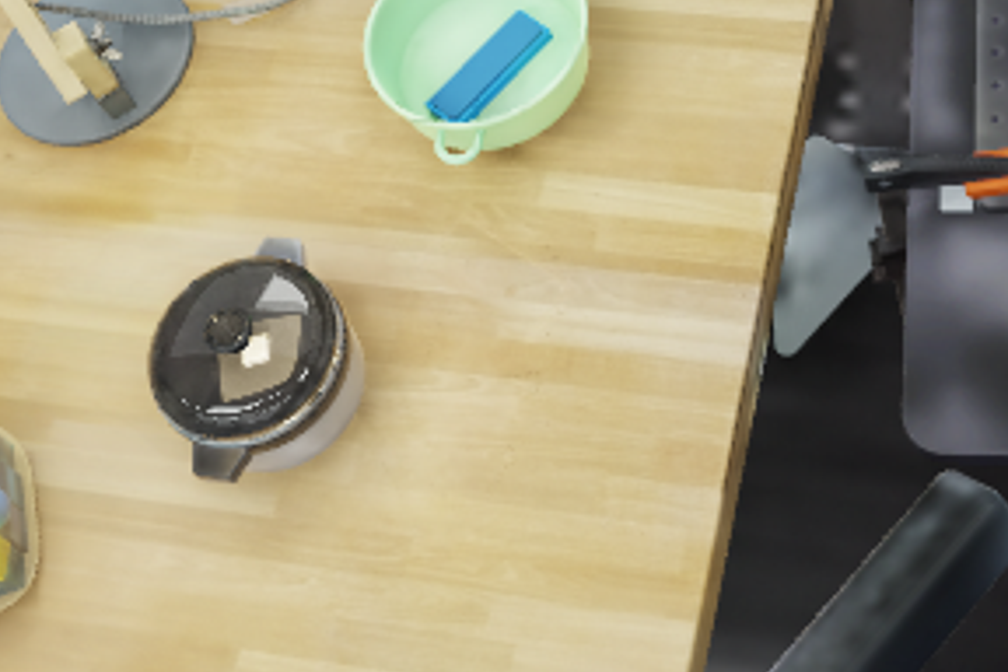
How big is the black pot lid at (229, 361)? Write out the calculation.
Real size ~ 11.9 cm
Endpoints: (171, 420), (314, 277)
Size in the image = sqrt((314 - 171)**2 + (420 - 277)**2) = 202 px
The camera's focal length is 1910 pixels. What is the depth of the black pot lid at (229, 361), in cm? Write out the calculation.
Distance from the camera = focal length * real size / size in the image = 1910 * 11.9 / 202 = 112.5 cm
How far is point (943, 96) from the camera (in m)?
1.264
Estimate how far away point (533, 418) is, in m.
1.193
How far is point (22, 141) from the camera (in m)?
1.368
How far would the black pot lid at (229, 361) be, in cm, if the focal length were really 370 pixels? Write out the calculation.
Distance from the camera = focal length * real size / size in the image = 370 * 11.9 / 202 = 21.8 cm
